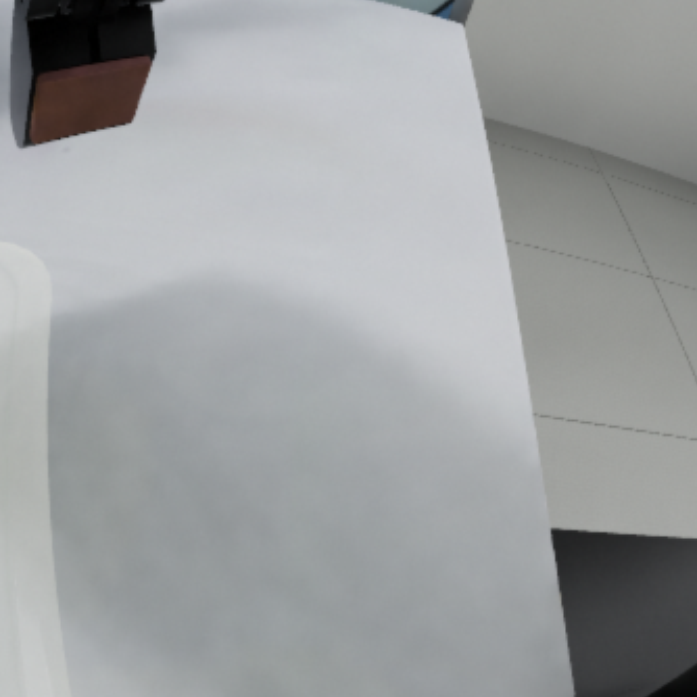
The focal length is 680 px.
Ranking the surface at (x=122, y=84) and the surface at (x=441, y=551) by distance from the camera, which comes out farther? Tell me briefly.
The surface at (x=441, y=551), by depth.
Ranking the surface at (x=579, y=485) and the surface at (x=284, y=282) by distance from the camera, which comes out farther? Tell me briefly.
The surface at (x=579, y=485), by depth.
Ranking the surface at (x=668, y=487) and the surface at (x=67, y=92) by distance from the camera, which comes out farther? Tell me briefly.
The surface at (x=668, y=487), by depth.
